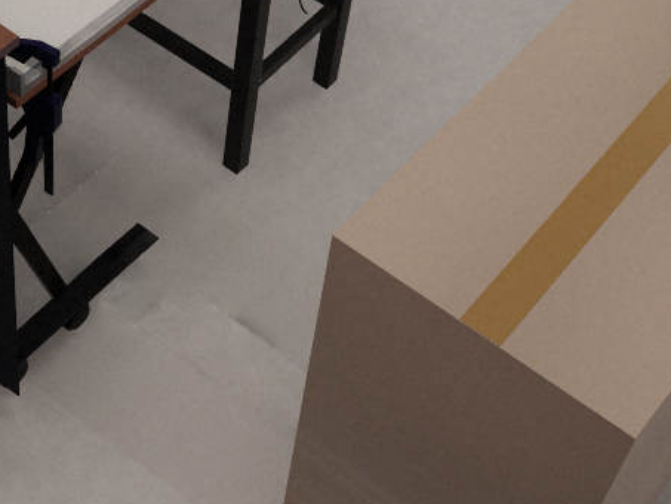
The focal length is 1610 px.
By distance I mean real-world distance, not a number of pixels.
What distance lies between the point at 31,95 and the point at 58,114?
2.49 inches

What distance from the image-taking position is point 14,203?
226.9 cm

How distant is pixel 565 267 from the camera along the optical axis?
162.6cm

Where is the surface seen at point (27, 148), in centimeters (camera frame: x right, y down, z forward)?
(-40.8, -13.7, 215.3)

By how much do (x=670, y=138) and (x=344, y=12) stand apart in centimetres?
127.0

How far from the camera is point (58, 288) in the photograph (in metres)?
2.593

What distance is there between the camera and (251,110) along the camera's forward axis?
281.1 cm

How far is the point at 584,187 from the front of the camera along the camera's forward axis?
1693mm

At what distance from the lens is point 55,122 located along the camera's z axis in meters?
2.084

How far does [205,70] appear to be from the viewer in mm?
2801

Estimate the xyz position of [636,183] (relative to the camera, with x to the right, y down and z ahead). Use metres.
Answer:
(0.320, -0.073, 1.706)

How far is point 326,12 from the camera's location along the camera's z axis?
2.896 metres

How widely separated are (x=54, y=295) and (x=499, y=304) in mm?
1177

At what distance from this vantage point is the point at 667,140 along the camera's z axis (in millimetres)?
1750

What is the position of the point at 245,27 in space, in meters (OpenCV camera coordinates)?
(-0.148, -0.368, 2.645)
